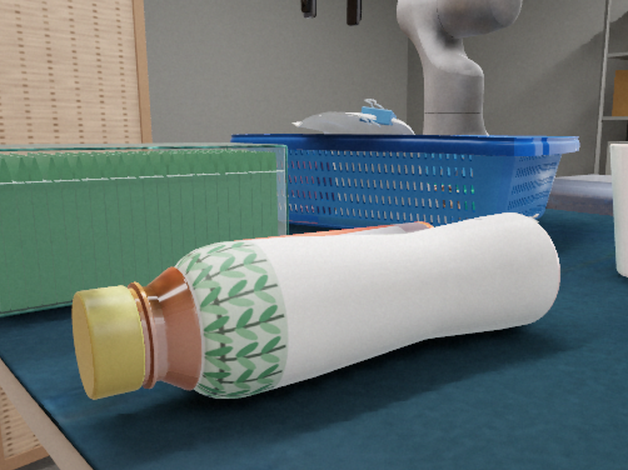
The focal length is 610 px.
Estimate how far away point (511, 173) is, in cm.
57.3
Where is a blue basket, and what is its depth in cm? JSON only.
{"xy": [504, 159], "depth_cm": 56.1}
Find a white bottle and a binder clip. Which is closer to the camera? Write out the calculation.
White bottle: pixel (360, 288), depth ~ 25.1 cm
Binder clip: pixel (378, 113), depth ~ 57.8 cm
Comparison: 25.1 < 57.8
Closer: white bottle
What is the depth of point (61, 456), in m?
0.244
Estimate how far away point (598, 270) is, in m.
0.492
